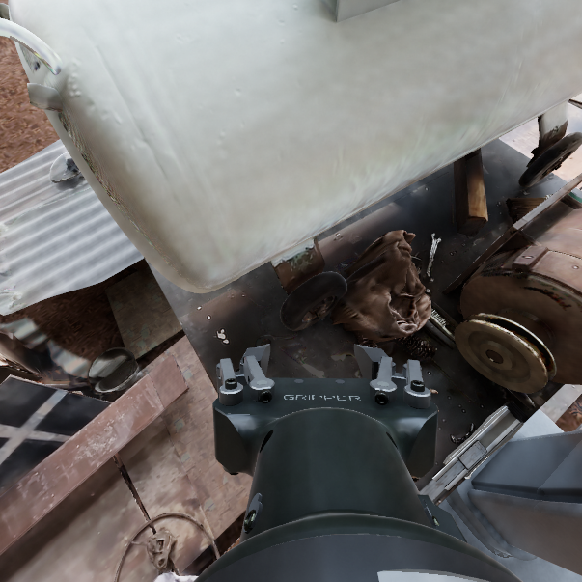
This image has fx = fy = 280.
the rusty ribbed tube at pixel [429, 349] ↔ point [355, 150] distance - 30.4 cm
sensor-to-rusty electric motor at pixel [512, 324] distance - 31.3 cm
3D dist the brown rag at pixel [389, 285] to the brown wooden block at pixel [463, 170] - 33.8 cm
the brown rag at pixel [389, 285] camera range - 38.9 cm
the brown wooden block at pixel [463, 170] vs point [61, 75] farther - the brown wooden block at pixel [463, 170]
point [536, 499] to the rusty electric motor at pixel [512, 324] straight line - 40.5 cm
